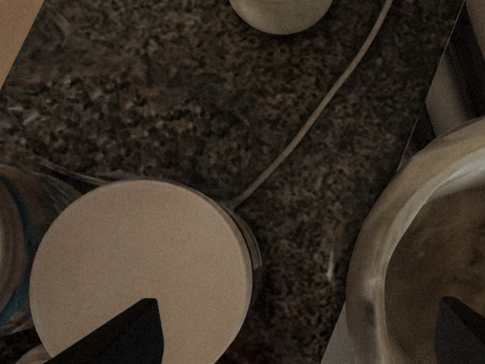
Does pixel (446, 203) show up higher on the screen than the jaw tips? Yes.
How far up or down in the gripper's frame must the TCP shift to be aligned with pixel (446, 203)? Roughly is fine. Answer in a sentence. Move the gripper 0.10 m down.
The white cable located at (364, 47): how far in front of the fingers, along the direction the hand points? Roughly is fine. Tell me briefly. 0.25 m forward.
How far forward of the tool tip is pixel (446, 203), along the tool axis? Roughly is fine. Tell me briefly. About 0.23 m, forward only.
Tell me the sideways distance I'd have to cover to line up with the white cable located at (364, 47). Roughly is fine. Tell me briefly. Around 0.04 m to the right.
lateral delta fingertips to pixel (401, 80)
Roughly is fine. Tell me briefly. About 0.06 m to the right, I think.
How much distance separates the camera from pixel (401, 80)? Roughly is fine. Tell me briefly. 0.34 m, roughly.
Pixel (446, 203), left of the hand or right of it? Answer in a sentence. That's right.
